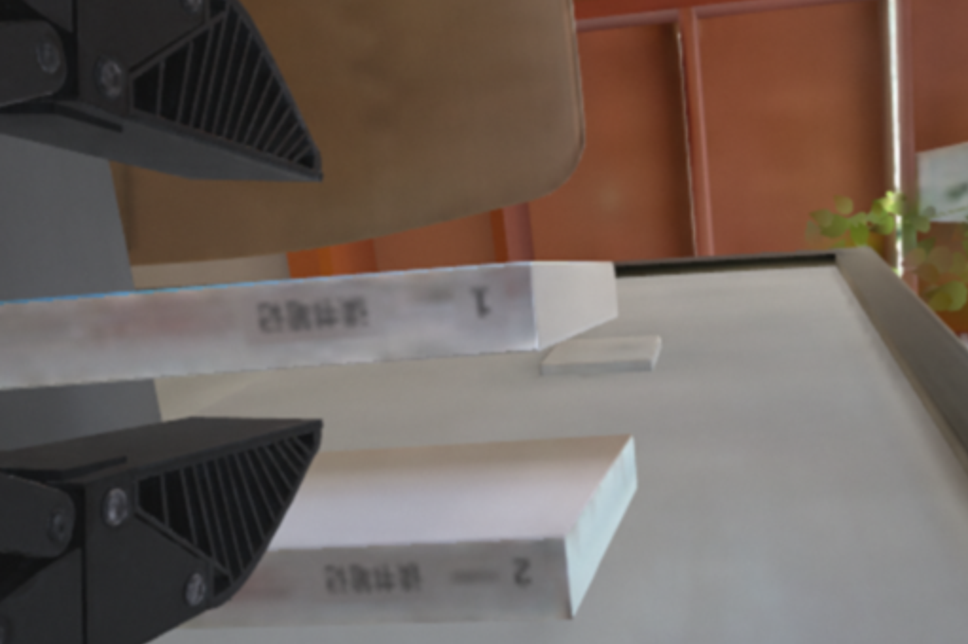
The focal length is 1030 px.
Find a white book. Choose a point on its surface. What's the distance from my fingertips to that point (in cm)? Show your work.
Where the fingertips would meet: at (267, 330), depth ≈ 19.6 cm
White book: at (393, 326), depth ≈ 26.0 cm
Ahead = object depth - fingertip depth = 26.0 - 19.6 = 6.4 cm
Right of the fingertips ≈ 1.0 cm
Down from the fingertips ≈ -0.4 cm
Straight-line distance = √(ahead² + right² + down²) = √(6.4² + 1.0² + (-0.4)²) = 6.5 cm
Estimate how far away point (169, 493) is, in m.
0.15
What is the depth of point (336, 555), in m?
0.29
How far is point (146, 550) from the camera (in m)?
0.14
